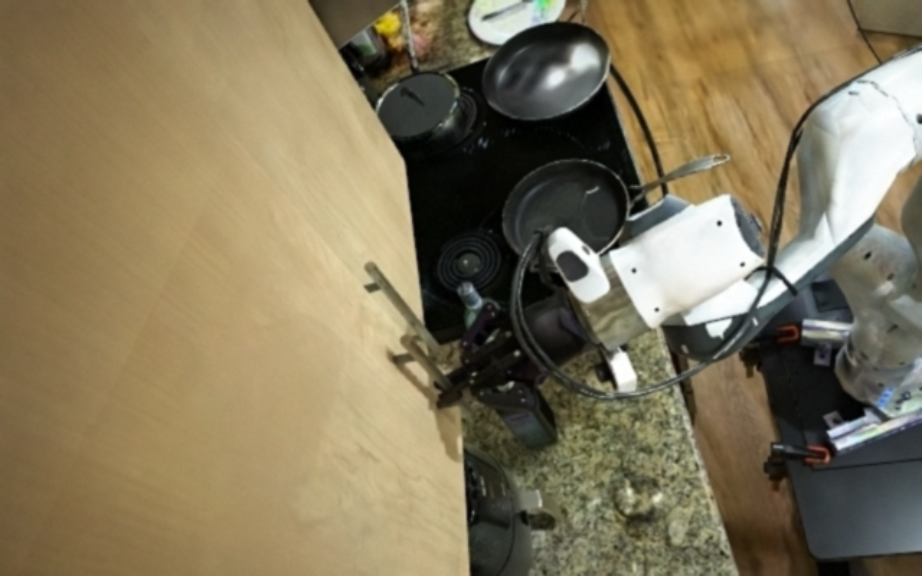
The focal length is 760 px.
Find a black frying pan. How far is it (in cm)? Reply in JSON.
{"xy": [579, 62], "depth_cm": 187.7}
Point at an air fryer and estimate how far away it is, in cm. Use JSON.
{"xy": [517, 566], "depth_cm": 129.1}
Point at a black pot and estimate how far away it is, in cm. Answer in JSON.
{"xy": [411, 147], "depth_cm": 183.6}
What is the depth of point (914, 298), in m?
1.079
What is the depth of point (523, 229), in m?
1.687
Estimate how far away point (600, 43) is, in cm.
184.5
